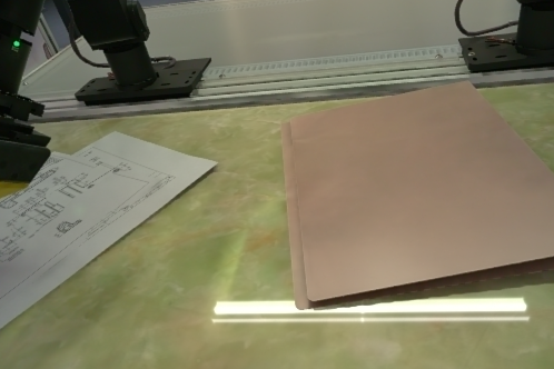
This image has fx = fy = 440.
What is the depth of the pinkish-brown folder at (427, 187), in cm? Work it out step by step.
Physical size ≈ 24.8 cm
Endpoints: (287, 211), (549, 168)
Apparent size = √((549 - 287)² + (211 - 168)²) = 266 px
Distance from the camera = focal length · physical size / apparent size = 440 · 24.8 / 266 = 41.0 cm
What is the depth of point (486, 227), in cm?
36.0
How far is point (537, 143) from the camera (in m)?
0.466
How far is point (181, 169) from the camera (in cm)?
51.4
